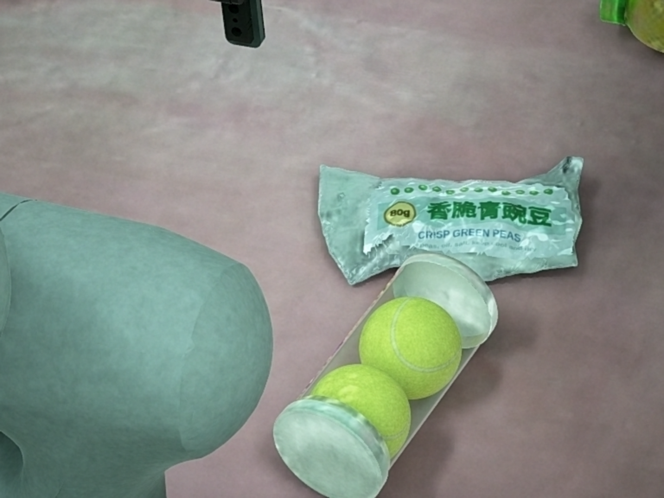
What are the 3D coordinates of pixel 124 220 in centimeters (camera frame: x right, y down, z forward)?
(-9.7, -1.3, 106.4)

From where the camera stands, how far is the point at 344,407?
138.2cm

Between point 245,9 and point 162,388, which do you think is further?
point 245,9

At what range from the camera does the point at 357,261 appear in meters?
1.564

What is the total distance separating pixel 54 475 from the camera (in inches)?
42.14

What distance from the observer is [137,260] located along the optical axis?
1028 millimetres

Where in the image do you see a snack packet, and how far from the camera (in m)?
[520, 216], 1.552 m

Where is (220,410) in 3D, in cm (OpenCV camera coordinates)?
(-5.1, 7.3, 102.8)

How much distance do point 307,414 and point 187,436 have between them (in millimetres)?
360

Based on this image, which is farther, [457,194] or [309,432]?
[457,194]

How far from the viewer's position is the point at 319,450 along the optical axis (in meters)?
1.401

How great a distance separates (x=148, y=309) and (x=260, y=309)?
0.059 metres

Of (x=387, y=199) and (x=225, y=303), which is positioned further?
(x=387, y=199)

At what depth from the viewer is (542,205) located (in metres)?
1.569

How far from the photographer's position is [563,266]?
154.7 centimetres

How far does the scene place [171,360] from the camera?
1010 millimetres

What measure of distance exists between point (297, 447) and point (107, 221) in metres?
0.389

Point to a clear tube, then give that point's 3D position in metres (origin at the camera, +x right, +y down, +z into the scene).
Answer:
(401,327), at (0.044, 0.049, 1.429)

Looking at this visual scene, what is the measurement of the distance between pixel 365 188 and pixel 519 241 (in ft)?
0.406
